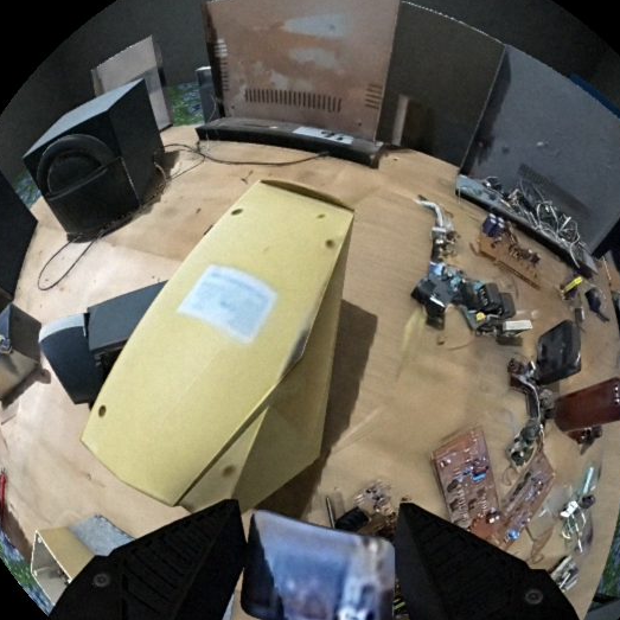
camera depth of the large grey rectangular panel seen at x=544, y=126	12.8 inches
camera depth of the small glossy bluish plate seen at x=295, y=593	2.3 inches
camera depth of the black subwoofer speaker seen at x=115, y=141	12.8 inches
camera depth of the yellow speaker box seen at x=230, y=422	5.5 inches
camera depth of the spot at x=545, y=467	9.5 inches
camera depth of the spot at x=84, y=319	9.2 inches
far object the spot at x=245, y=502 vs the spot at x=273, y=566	the spot at x=245, y=502
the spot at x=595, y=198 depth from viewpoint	13.6 inches
